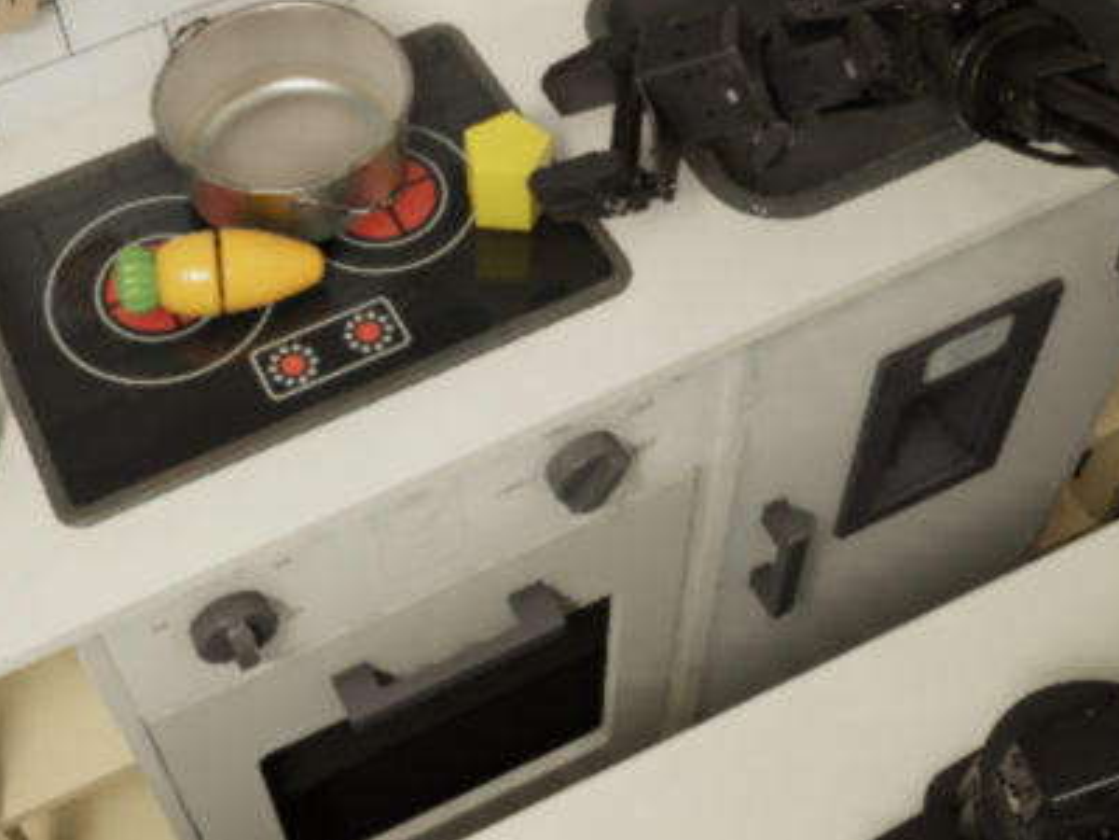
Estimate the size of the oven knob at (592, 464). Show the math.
Real size ≈ 4.0 cm
Edges: (557, 500), (617, 439)
Apparent size = √((617 − 557)² + (500 − 439)²) = 86 px
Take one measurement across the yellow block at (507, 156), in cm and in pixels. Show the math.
Real size ≈ 5.3 cm
Edges: (507, 112), (507, 228)
Apparent size = 228 − 112 = 116 px
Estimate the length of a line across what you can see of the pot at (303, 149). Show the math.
Real size ≈ 11.6 cm
Edges: (151, 121), (404, 121)
Apparent size = 404 − 151 = 253 px
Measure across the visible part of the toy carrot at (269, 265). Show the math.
Real size ≈ 3.0 cm
Edges: (269, 233), (269, 301)
Apparent size = 301 − 233 = 68 px
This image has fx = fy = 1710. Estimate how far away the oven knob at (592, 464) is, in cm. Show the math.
Depth = focal length × real size / apparent size = 1710 × 4.0 / 86 = 79.5 cm
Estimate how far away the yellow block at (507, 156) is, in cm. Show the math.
Depth = focal length × real size / apparent size = 1710 × 5.3 / 116 = 78.1 cm
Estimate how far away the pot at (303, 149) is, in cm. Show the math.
Depth = focal length × real size / apparent size = 1710 × 11.6 / 253 = 78.4 cm
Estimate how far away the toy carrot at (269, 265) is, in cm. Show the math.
Depth = focal length × real size / apparent size = 1710 × 3.0 / 68 = 75.4 cm
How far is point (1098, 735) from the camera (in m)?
0.587
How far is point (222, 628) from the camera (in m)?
0.741
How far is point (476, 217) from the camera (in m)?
0.783
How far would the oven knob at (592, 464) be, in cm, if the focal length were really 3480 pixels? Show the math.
Depth = focal length × real size / apparent size = 3480 × 4.0 / 86 = 161.9 cm
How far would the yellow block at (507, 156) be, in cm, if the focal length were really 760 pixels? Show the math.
Depth = focal length × real size / apparent size = 760 × 5.3 / 116 = 34.7 cm
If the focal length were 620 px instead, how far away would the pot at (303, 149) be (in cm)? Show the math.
Depth = focal length × real size / apparent size = 620 × 11.6 / 253 = 28.4 cm
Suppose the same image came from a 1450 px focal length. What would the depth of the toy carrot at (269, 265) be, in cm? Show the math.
Depth = focal length × real size / apparent size = 1450 × 3.0 / 68 = 64.0 cm
